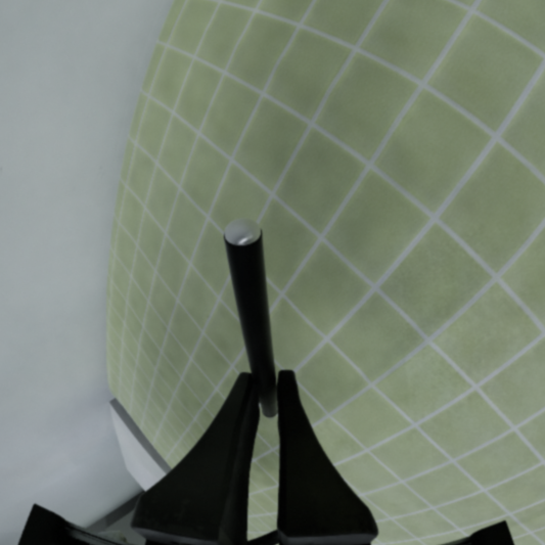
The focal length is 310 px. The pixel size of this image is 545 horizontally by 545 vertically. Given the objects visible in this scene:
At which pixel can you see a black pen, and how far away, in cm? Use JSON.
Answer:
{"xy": [248, 238], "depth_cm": 5.9}

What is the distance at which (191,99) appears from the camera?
195mm

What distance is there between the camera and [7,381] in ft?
1.059

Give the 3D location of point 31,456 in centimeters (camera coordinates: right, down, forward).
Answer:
(-60.1, 45.3, 49.6)

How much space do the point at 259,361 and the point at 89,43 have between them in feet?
0.843

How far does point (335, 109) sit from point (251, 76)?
63 millimetres

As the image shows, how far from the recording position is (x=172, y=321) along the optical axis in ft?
0.949

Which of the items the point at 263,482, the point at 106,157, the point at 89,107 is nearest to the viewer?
the point at 89,107

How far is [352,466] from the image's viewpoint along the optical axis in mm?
197

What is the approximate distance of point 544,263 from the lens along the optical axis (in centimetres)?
9.5

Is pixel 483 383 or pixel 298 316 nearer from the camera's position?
pixel 483 383

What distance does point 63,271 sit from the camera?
308mm

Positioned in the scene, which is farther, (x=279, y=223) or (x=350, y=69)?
(x=279, y=223)

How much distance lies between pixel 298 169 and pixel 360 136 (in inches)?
1.57

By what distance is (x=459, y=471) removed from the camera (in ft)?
0.467

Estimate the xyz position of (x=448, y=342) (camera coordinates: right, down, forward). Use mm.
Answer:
(87, 35, 132)

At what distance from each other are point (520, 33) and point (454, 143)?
0.212 ft

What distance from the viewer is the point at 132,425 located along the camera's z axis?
0.612m
